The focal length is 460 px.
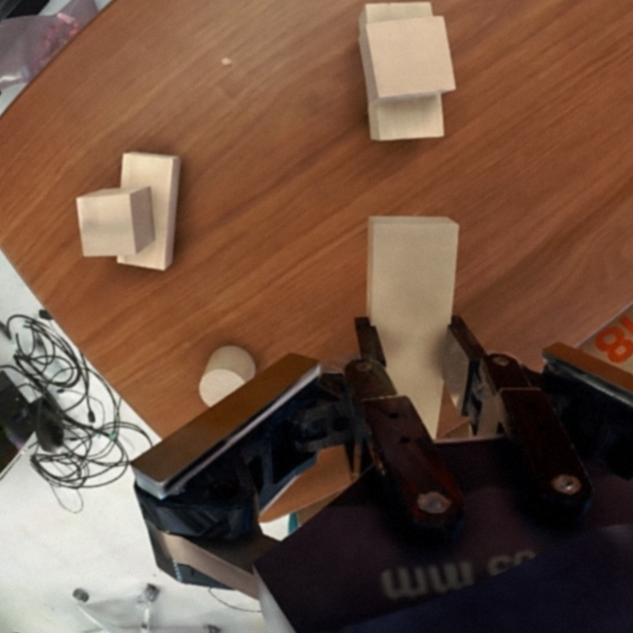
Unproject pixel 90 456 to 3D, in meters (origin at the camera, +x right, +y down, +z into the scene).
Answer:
(-0.694, 0.449, 1.263)

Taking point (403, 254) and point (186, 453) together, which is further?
point (403, 254)

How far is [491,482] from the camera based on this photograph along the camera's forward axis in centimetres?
8.2

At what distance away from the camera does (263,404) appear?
10.1 cm

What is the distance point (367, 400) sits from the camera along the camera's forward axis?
10.2 cm

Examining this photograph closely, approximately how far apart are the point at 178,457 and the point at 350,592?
1.58 inches

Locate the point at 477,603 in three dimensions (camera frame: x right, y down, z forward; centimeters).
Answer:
(1.6, 3.0, 3.9)

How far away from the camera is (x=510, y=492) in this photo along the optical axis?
7.9cm

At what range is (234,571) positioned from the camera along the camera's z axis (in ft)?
0.242

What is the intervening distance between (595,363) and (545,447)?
4.5 cm

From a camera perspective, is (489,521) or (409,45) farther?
(409,45)

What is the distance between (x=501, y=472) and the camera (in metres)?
0.085

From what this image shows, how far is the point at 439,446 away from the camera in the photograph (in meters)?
0.095

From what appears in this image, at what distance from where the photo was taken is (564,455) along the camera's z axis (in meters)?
0.078

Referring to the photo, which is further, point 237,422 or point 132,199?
point 132,199

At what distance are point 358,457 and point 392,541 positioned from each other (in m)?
0.035

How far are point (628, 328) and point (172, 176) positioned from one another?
0.313m
